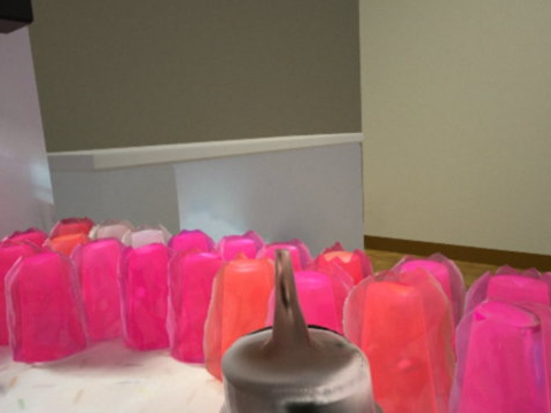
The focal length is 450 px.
Kindly provide the distance between the wrapped cup at pixel (36, 339) and the spot at (290, 324). -> The wrapped cup at pixel (36, 339) and the spot at (290, 324) are 517 mm apart.
Is the wrapped cup at pixel (36, 339) more in the foreground than the spot at (316, 378)? -> no
Estimate, in the real 3D scene, the distance from the spot at (357, 373) to the spot at (278, 260). -> Taking depth into account, the spot at (357, 373) and the spot at (278, 260) are 34 mm apart.
How distant is the spot at (316, 378) from the spot at (233, 347)? -> A string stretched from the spot at (233, 347) to the spot at (316, 378) would measure 30 mm.
What's the camera's distance to the spot at (212, 255)? -> Seen from the camera, the spot at (212, 255) lies at a depth of 541 mm.
How far is the spot at (40, 258) from the spot at (212, 255)? -> The vector from the spot at (40, 258) to the spot at (212, 255) has a length of 217 mm.
